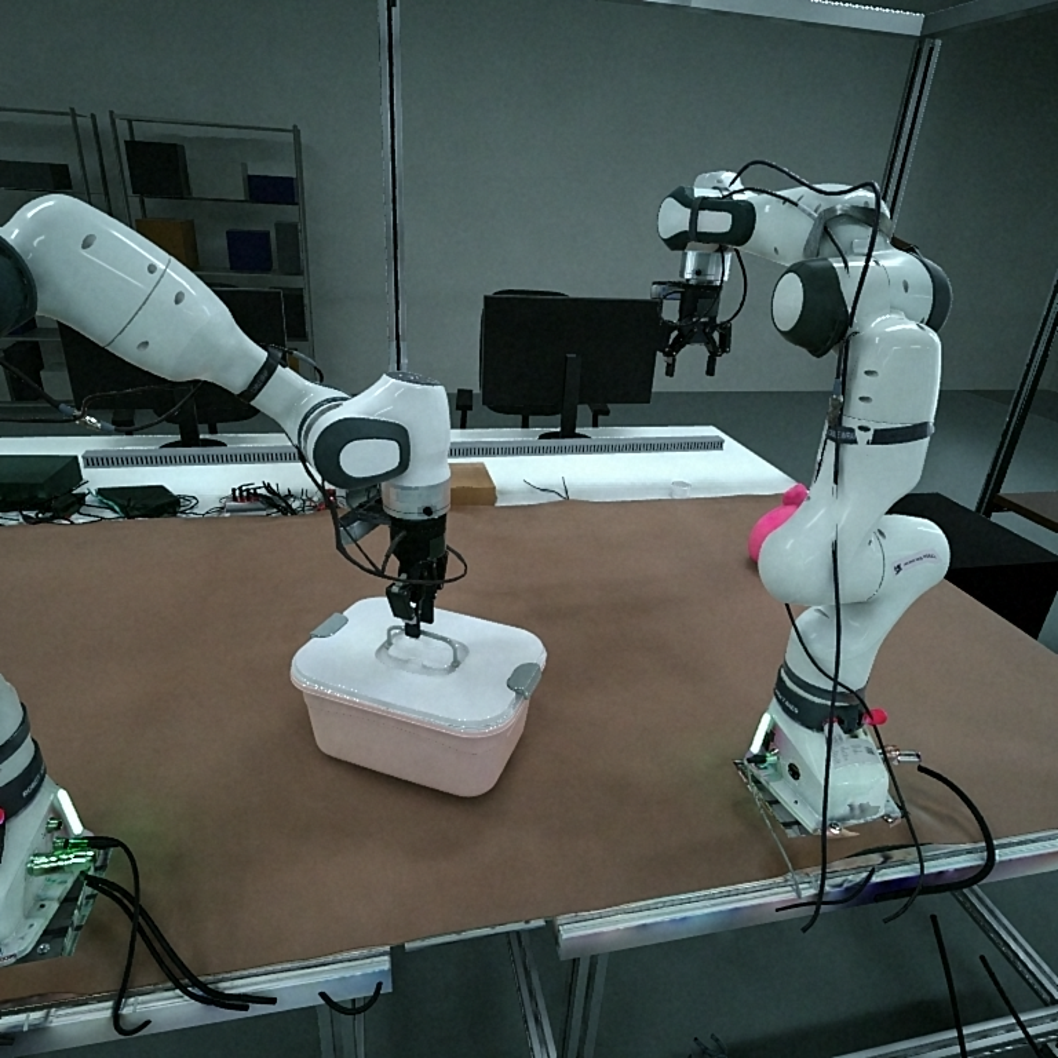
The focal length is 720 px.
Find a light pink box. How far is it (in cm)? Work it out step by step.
Location: (371, 745)
Edge pixels: (311, 723), (513, 749)
Apparent size = sqrt((513 - 311)^2 + (749 - 723)^2) = 204 px
Actual size: about 28.8 cm
Depth = focal length * actual size / apparent size = 720 * 28.8 / 204 = 101.6 cm
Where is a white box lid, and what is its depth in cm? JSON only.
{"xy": [368, 655], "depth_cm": 102.4}
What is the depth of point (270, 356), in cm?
85.3
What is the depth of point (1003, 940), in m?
1.475
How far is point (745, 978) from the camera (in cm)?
155.0
